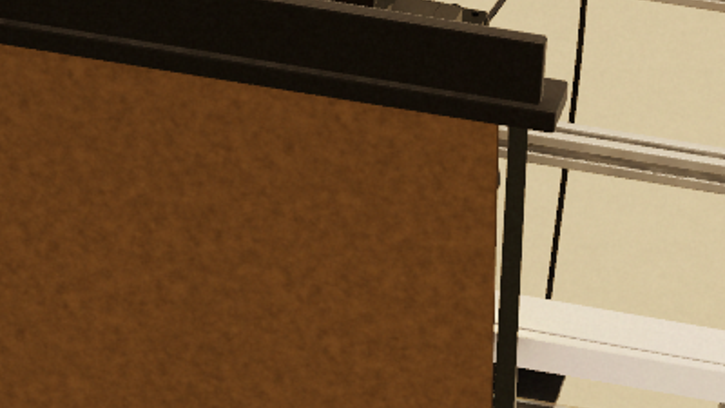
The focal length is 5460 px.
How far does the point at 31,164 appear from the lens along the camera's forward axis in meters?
2.566

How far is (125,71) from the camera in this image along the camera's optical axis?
8.292 feet

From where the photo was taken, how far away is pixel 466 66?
2482 mm

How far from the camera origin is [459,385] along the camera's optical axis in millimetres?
2572

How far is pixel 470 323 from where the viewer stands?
8.376ft

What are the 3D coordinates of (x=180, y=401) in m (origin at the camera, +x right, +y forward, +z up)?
(-0.087, 2.615, -0.095)

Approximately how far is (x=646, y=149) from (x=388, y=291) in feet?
2.007

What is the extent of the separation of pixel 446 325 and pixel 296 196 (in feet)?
0.309

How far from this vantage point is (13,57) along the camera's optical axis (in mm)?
2538

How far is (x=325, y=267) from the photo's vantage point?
8.386 feet

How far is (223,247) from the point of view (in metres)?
2.564

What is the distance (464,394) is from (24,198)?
22.7 cm

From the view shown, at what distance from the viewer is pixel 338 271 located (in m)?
2.555

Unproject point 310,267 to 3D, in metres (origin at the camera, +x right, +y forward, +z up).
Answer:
(-0.024, 2.558, -0.030)

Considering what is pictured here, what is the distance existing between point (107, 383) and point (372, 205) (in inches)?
6.92

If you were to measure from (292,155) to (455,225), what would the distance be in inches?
3.24

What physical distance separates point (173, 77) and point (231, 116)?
1.28 inches

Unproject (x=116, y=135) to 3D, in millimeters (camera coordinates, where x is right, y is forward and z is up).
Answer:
(-115, 2546, 32)
